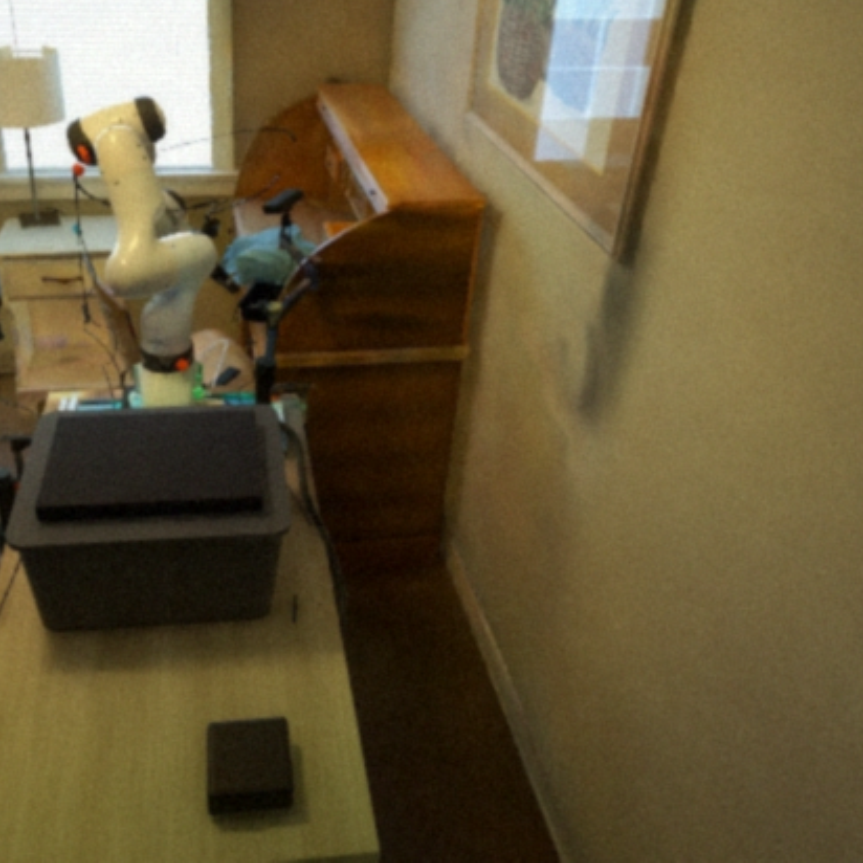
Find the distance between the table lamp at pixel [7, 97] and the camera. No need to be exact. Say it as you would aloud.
two hundred eighty-eight centimetres
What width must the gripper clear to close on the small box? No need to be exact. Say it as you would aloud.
twelve centimetres
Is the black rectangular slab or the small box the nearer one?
the small box
